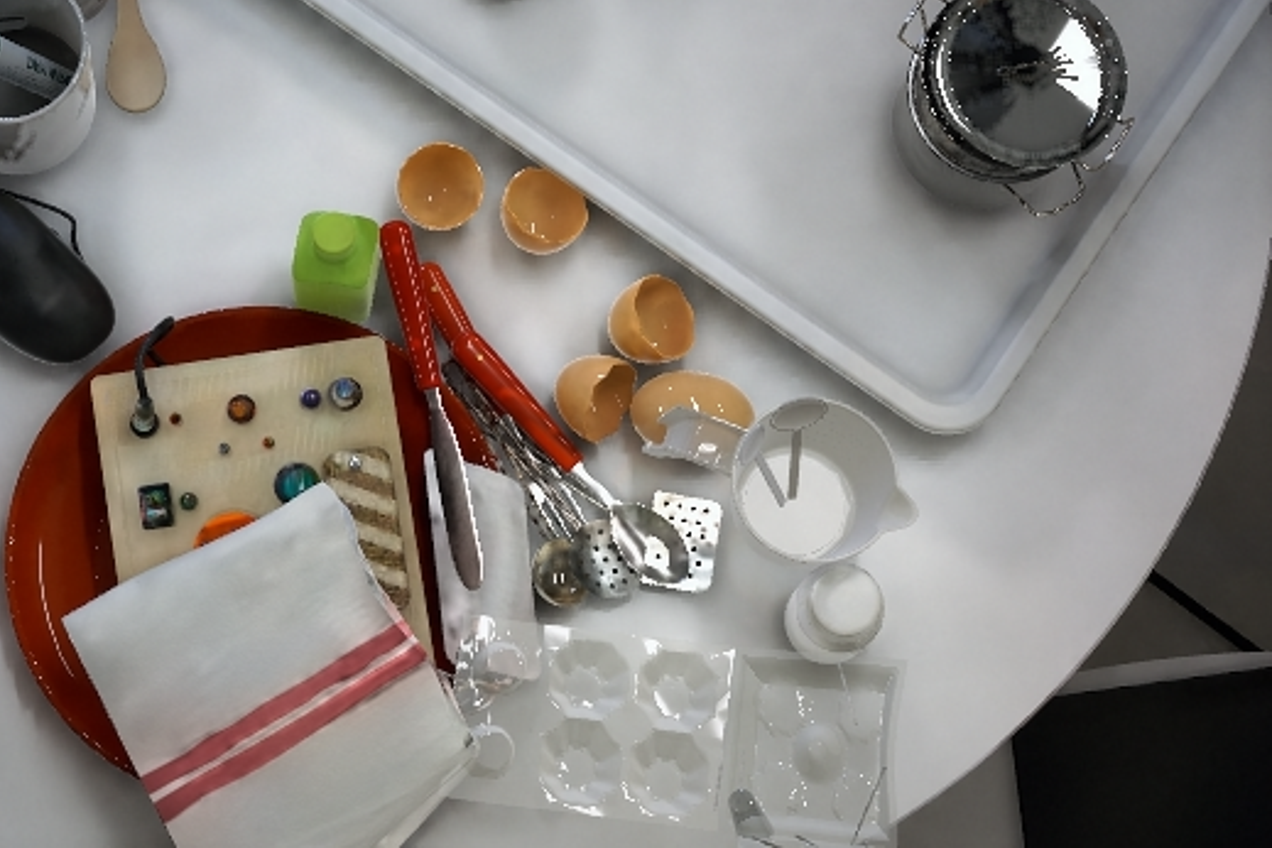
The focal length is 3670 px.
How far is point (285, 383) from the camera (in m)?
1.841
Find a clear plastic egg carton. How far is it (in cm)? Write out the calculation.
Pixel: (797, 756)
Edges: (666, 825), (686, 639)
Size in pixels = √((686 − 666)² + (825 − 639)²) = 187 px
Physical size ≈ 9.3 cm
Distance = focal length × physical size / size in pixels = 3670 × 9.3 / 187 = 182.5 cm
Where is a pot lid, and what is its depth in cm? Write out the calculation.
Pixel: (1025, 62)
Edges: (958, 1), (1100, 143)
Size in pixels = √((1100 − 958)² + (143 − 1)²) = 201 px
Physical size ≈ 10.0 cm
Distance = focal length × physical size / size in pixels = 3670 × 10.0 / 201 = 182.6 cm
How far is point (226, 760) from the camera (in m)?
1.789
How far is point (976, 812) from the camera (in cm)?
217.9
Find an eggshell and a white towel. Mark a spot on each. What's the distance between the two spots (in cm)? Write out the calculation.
Eggshell: at (437, 175), depth ≈ 191.0 cm
White towel: at (214, 665), depth ≈ 178.5 cm
Gap across the image ≈ 26.8 cm
Depth gap = 191.0 − 178.5 = 12.5 cm
Distance = √(gap across the image² + depth gap²) = √(26.8² + 12.5²) = 29.6 cm
